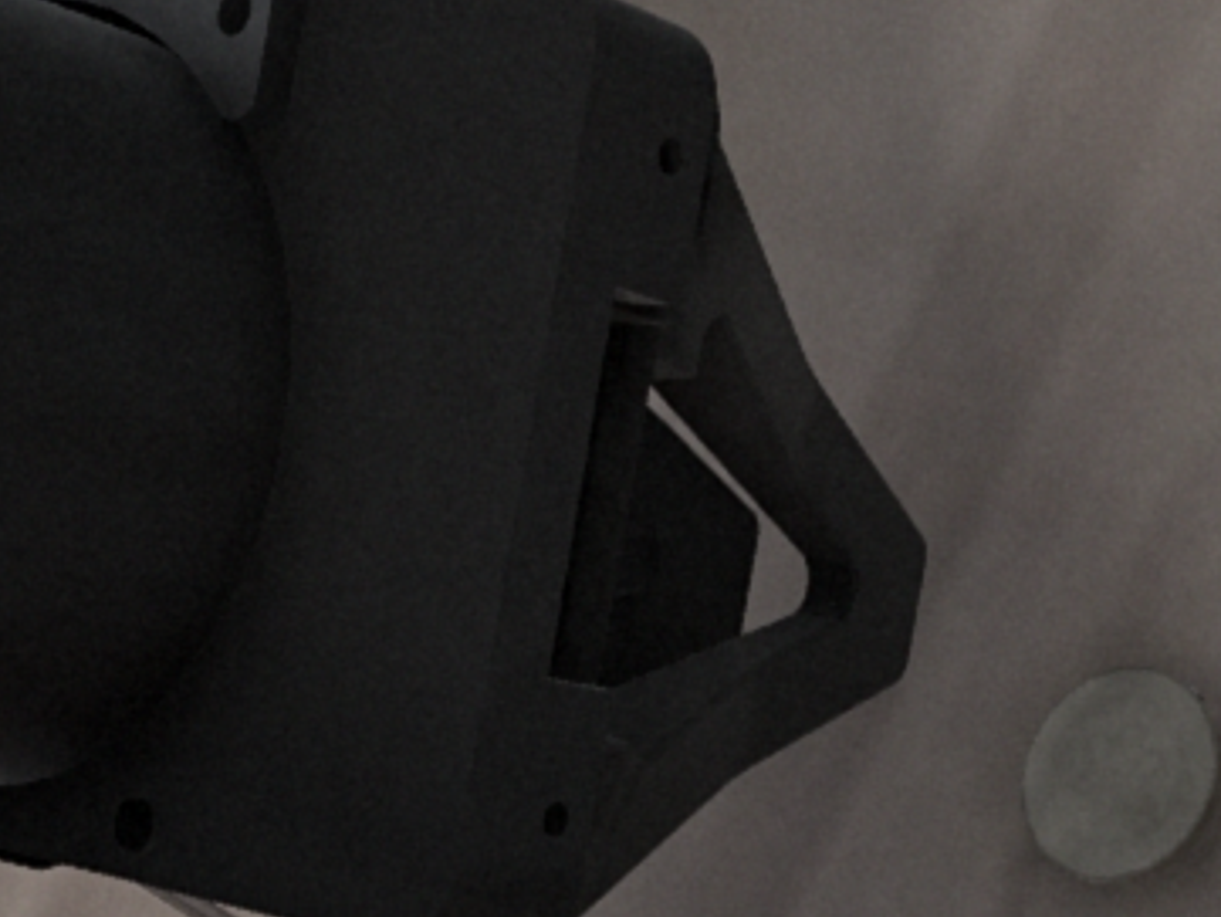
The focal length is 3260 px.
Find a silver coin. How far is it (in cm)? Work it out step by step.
Position in the image: (1127, 783)
Opposite edges: (1122, 667), (1122, 883)
Size in the image = 883 − 667 = 216 px
Actual size ≈ 2.5 cm
Distance from the camera = focal length × actual size / size in the image = 3260 × 2.5 / 216 = 37.7 cm
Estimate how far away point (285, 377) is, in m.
0.225
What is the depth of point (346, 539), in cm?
22.1
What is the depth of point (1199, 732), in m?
0.360
